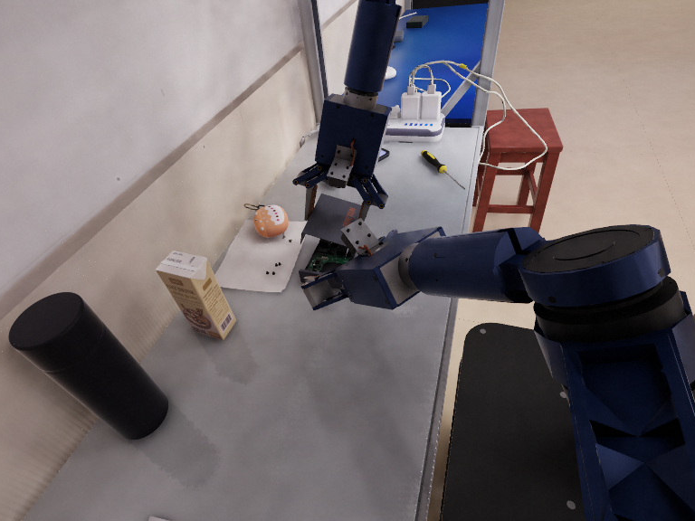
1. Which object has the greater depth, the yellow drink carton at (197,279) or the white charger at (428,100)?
the white charger
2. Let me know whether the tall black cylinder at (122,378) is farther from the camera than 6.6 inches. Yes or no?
yes
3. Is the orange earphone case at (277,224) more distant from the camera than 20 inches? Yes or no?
yes
